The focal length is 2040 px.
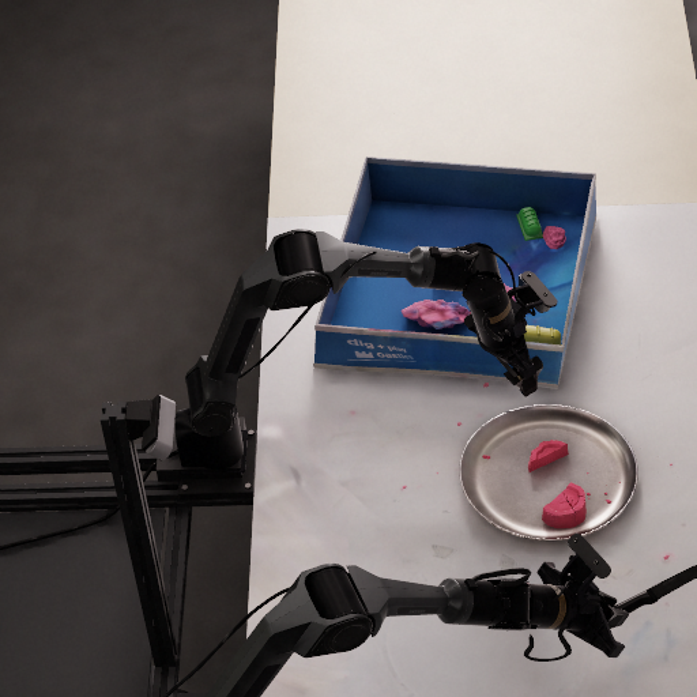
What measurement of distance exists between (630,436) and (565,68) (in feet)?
2.88

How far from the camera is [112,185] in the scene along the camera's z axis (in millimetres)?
4645

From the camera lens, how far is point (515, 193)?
3.38 metres

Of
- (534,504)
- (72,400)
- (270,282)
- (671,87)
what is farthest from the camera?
(72,400)

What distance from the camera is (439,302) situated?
3.23 metres

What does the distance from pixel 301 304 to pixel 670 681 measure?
713 millimetres

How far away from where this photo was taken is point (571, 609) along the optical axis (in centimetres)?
262.8

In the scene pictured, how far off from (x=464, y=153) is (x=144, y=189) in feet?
4.23

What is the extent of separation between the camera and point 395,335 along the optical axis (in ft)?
10.21

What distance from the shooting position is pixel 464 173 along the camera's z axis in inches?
132.72

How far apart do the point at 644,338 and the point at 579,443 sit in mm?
243

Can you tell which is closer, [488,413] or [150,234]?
[488,413]

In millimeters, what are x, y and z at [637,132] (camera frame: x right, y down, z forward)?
(501, -374, 3535)

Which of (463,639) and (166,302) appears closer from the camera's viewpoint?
(463,639)

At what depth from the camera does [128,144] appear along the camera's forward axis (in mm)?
4739

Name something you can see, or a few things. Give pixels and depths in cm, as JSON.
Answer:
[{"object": "silver metal plate", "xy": [500, 489], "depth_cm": 300.0}, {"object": "pink dough", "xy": [558, 448], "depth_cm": 301.7}, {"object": "black knife", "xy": [660, 588], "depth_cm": 276.5}, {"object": "green mould", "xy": [532, 226], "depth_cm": 334.9}]

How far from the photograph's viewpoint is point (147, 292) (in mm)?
4401

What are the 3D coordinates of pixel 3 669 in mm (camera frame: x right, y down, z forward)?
(-484, 450, 2862)
